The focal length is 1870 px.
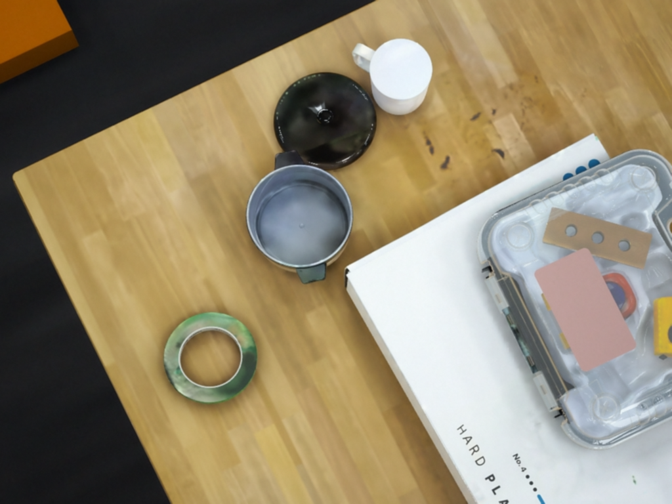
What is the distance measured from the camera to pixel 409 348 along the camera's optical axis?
2084 millimetres

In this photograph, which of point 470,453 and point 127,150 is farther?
point 127,150

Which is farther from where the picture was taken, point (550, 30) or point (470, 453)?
point (550, 30)

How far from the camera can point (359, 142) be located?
2.237m

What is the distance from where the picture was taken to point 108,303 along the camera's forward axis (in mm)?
2209

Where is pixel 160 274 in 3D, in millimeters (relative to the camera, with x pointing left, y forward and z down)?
(208, 2216, 27)

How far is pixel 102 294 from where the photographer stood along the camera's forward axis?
221.1 centimetres

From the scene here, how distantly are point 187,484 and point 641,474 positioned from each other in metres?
0.521

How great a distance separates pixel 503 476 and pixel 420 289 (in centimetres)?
22.7

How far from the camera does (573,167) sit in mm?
2123

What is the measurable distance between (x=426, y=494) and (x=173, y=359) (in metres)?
0.333

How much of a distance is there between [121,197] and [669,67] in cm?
67.9

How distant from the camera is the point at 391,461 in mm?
2171

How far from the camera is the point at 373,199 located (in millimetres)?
2233

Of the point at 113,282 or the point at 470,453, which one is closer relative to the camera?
the point at 470,453

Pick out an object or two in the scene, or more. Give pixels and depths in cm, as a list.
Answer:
- gray pot (290, 215): 222.7 cm
- white cup (409, 66): 217.9 cm
- black round lid (323, 115): 222.6 cm
- green tape roll (237, 382): 216.6 cm

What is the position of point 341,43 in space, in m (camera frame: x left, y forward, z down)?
(-0.007, 2.272, -0.253)

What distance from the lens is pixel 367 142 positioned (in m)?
2.239
